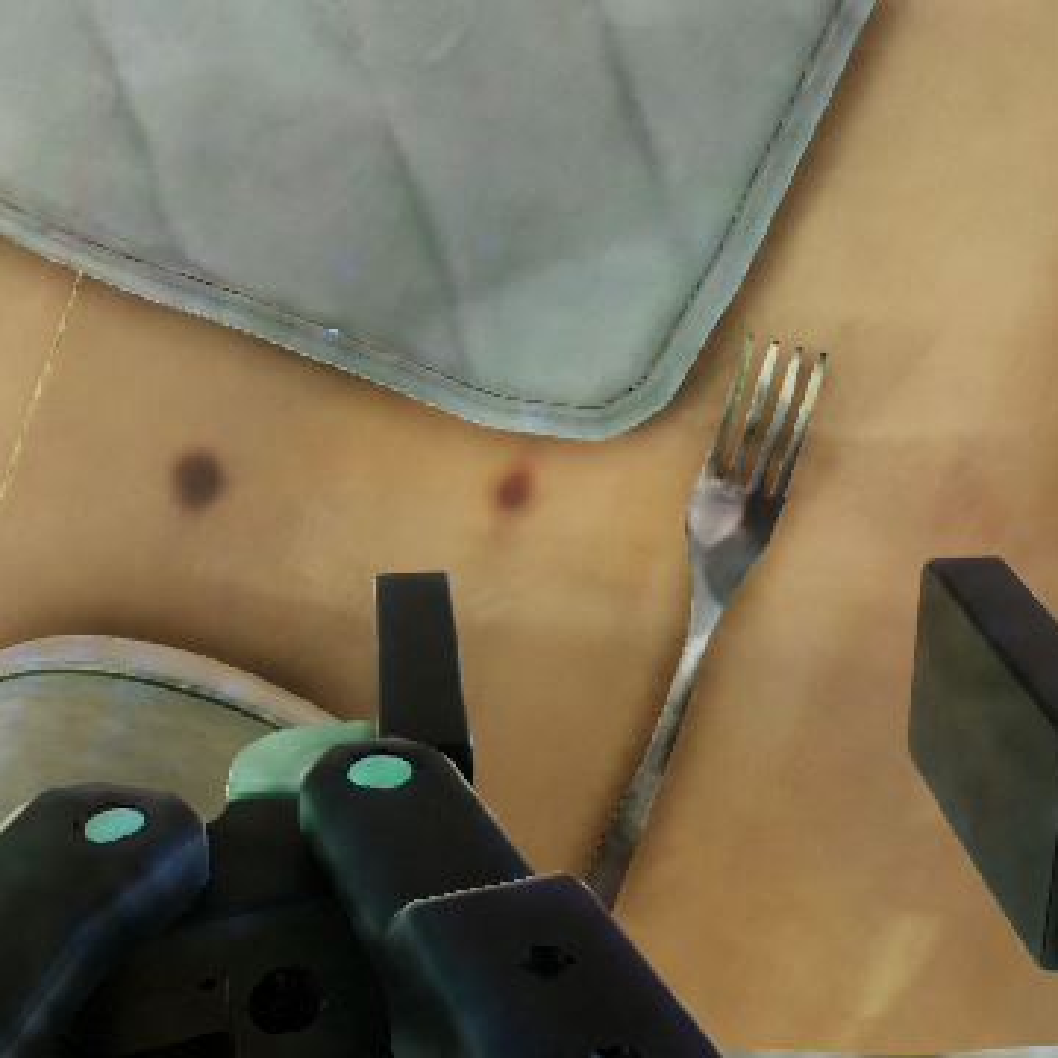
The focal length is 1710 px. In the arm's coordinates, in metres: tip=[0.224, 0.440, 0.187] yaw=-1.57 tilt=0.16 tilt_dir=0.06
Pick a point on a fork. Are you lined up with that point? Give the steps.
Fork: pixel (718, 509)
Where the gripper would land: (516, 373)
Gap right in the image: about 0.048 m
Gap up in the image: about -0.035 m
Image right, in the arm's axes = (cos(yaw), sin(yaw)) = (cos(-1.57), sin(-1.57)) = (0.001, -1.000)
Image up, in the arm's axes = (-sin(yaw), cos(yaw)) = (1.000, 0.001)
Move = gap right * image right + gap up * image up = 0.048 * (0.001, -1.000) + (-0.035) * (1.000, 0.001) = (-0.035, -0.048) m
Target = tip + move = (0.224, 0.440) + (-0.035, -0.048) = (0.189, 0.392) m
Length of the move = sqrt((-0.035)^2 + (-0.048)^2) = 0.059 m
Lined up (within 0.02 m)? 0.059 >= 0.02, so no
